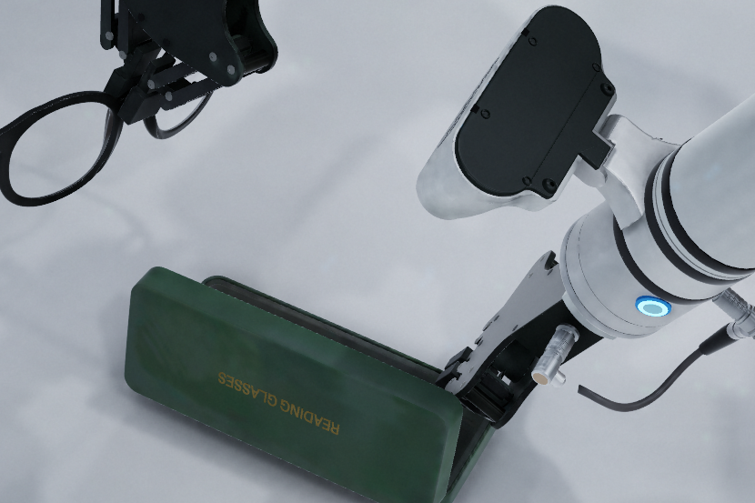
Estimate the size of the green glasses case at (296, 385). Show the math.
Actual span ≈ 17.3 cm
Opposite edges: (129, 310), (474, 465)
Span in pixels = √((474 − 129)² + (465 − 310)²) = 378 px
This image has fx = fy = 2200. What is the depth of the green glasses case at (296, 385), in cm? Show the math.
Distance = focal length × actual span ÷ span in pixels = 2200 × 17.3 ÷ 378 = 100.7 cm
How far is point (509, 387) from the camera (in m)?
0.98
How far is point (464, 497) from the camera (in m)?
1.02
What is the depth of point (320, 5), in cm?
121.0
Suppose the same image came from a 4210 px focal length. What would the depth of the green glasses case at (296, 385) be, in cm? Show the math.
Distance = focal length × actual span ÷ span in pixels = 4210 × 17.3 ÷ 378 = 192.7 cm
